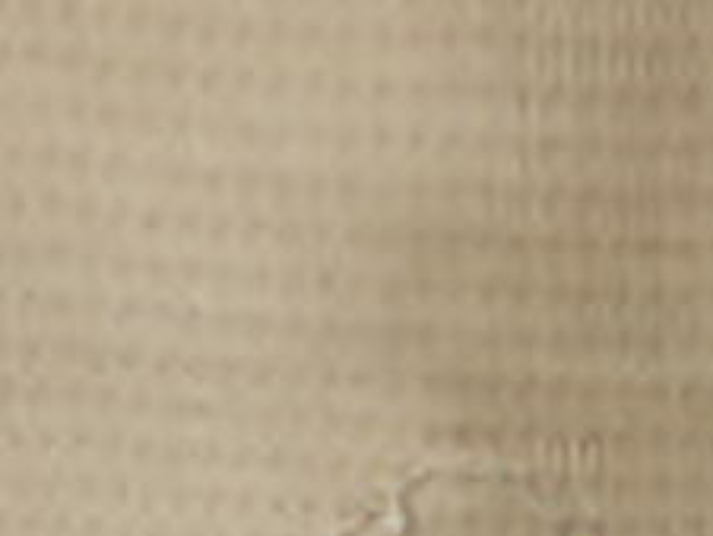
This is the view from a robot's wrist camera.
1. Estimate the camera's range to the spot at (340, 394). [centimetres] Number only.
22.0
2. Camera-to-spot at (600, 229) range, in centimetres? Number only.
19.3
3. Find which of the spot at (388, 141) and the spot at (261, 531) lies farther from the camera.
spot at (261, 531)
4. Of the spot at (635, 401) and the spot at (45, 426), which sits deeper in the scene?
spot at (45, 426)
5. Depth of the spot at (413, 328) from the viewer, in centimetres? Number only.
21.1
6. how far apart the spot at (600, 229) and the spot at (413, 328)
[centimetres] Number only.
5.1
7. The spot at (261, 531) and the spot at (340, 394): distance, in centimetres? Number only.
4.1
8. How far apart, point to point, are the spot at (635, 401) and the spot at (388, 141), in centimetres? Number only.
8.5
